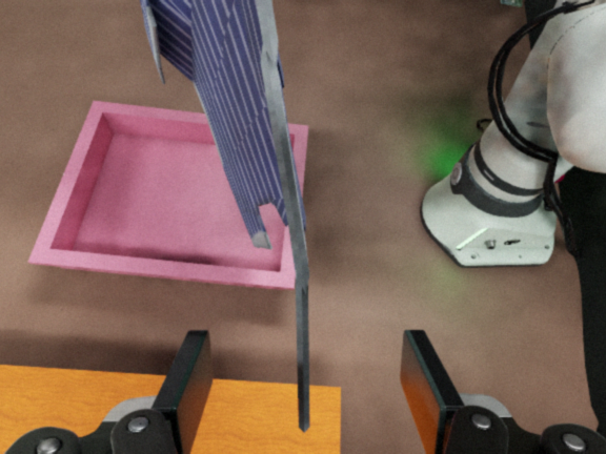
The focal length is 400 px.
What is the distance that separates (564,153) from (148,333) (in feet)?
1.815

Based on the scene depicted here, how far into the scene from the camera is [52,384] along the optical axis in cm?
46.0

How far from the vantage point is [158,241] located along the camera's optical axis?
630 millimetres

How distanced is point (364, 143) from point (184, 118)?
32.9 centimetres

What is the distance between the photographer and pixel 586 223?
65.9 cm

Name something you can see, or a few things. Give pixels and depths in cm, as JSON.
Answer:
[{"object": "striped garment", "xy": [196, 36], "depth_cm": 38.7}]

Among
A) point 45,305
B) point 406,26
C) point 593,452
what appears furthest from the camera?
point 406,26

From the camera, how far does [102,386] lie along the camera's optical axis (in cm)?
46.3

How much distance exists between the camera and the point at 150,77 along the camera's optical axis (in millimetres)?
782

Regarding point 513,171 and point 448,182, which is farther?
point 448,182

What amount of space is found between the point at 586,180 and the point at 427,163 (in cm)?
26.2

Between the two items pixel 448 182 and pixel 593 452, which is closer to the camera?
pixel 593 452

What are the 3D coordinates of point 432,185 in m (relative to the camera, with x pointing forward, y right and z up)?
(0.727, 0.237, 0.076)

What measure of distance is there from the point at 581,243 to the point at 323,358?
47.7cm

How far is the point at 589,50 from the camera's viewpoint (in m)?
0.342

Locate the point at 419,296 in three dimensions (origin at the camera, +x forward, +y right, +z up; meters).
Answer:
(0.632, 0.185, -0.111)

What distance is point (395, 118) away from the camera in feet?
2.591

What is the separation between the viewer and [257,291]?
613 mm
